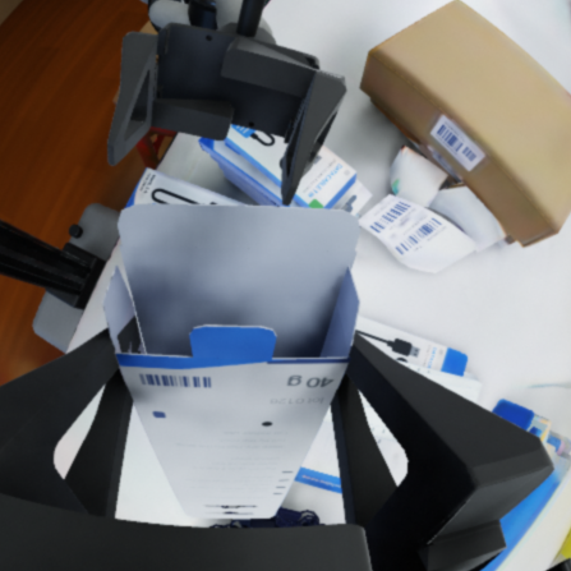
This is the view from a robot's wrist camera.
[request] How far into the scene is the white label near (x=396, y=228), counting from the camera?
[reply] approximately 418mm
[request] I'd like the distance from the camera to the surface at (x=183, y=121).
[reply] approximately 220mm
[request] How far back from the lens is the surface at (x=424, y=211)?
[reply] approximately 416mm
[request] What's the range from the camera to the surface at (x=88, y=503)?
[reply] approximately 77mm
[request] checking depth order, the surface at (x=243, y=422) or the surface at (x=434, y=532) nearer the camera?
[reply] the surface at (x=434, y=532)
